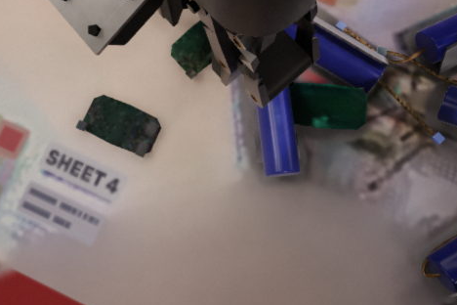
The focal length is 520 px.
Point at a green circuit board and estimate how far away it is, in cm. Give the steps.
Position in the image: (142, 137)
Endpoints: (87, 109), (156, 140)
Span in the image = √((156 - 87)² + (140 - 109)²) = 76 px
Real span ≈ 4.3 cm
Depth = focal length × real span / span in the image = 520 × 4.3 / 76 = 29.4 cm
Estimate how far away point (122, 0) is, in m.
0.160
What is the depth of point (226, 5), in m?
0.143
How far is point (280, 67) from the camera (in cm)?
21.4
